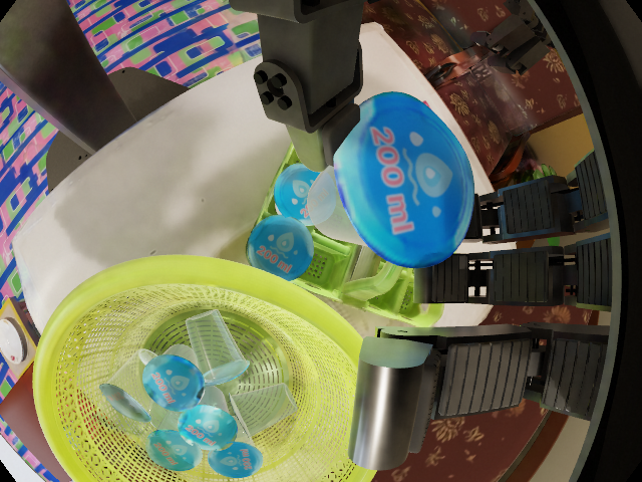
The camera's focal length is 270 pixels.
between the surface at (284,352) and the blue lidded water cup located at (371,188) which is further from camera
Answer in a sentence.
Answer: Ranking the surface at (284,352) and the blue lidded water cup located at (371,188) by depth, the farther comes out as the surface at (284,352).
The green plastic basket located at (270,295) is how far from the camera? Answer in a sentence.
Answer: The green plastic basket located at (270,295) is at a depth of 18.8 cm.
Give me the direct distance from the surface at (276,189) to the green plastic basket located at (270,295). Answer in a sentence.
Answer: A straight line from the surface at (276,189) to the green plastic basket located at (270,295) would be 13.1 cm long.
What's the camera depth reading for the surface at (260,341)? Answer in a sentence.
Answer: The surface at (260,341) lies at roughly 34.1 cm from the camera.
